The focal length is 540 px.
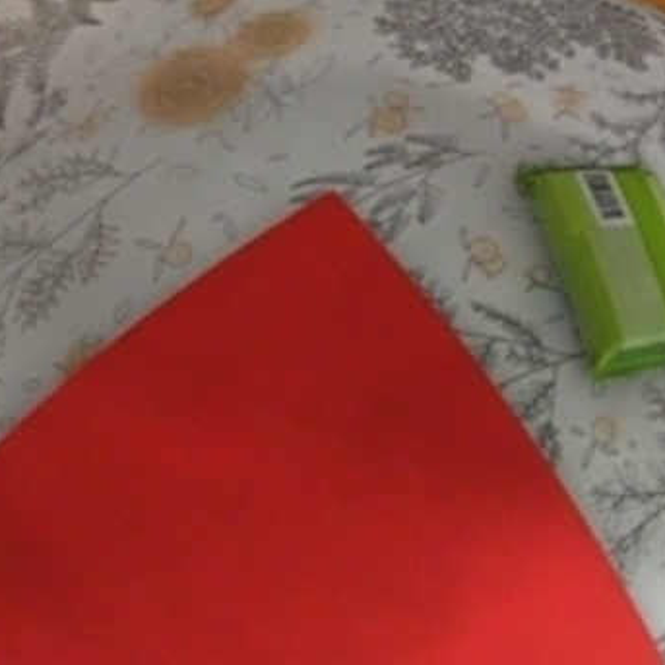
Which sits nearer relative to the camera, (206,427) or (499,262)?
(206,427)

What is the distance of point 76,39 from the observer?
0.213m

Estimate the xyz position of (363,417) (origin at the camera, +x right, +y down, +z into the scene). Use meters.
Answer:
(0.009, 0.025, 0.155)

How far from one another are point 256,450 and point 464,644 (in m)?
0.084

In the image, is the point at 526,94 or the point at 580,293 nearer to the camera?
the point at 580,293

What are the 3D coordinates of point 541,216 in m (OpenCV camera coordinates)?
(0.070, -0.043, 0.175)

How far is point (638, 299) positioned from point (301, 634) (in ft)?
0.477

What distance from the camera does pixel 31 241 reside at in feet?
0.588

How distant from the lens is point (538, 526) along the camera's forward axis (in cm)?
14.5

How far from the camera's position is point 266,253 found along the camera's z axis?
17.1 centimetres

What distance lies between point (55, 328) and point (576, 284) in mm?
171

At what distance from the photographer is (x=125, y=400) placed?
0.157m

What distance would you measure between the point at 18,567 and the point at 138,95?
0.181 metres

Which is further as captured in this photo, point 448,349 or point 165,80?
point 165,80

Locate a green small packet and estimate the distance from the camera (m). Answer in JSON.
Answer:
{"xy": [623, 260], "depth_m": 0.156}

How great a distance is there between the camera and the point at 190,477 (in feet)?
0.490

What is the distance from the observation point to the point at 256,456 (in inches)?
5.96

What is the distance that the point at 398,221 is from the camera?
178 mm
